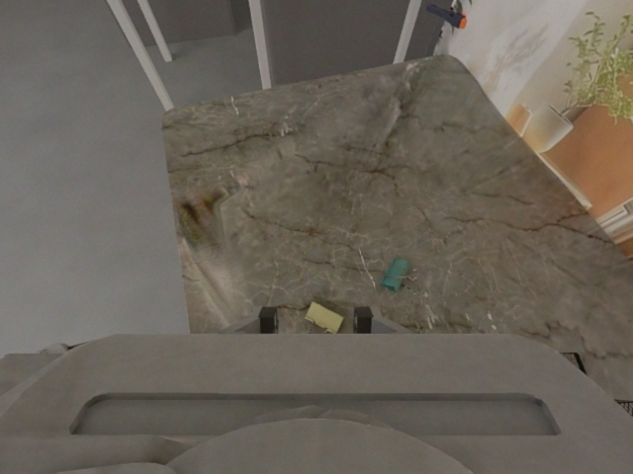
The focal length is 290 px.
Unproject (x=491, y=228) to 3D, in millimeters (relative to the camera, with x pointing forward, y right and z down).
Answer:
(497, 300, -14)

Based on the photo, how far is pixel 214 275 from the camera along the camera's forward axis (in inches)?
17.68

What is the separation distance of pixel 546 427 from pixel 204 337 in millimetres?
124

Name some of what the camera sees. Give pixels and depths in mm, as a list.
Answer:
- yellow binder clip [334,322]: 408 mm
- teal binder clip [403,266]: 442 mm

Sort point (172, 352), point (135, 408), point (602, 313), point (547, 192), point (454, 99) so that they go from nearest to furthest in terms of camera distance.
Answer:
point (135, 408) → point (172, 352) → point (602, 313) → point (547, 192) → point (454, 99)

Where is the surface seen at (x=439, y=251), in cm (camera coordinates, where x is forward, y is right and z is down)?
(47.6, 20.3, 2.4)

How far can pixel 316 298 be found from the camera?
437 millimetres

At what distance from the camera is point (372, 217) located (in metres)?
0.500

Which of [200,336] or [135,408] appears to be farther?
[200,336]

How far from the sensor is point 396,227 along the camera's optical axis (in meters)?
0.493

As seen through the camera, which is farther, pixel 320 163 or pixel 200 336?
pixel 320 163

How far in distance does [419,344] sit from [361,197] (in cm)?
41.5

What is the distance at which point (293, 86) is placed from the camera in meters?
0.641

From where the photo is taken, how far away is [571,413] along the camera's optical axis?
0.086m

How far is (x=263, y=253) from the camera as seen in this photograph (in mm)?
467

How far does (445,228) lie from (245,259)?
339 mm

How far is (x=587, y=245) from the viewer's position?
0.487 m

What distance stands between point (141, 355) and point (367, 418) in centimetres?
9.1
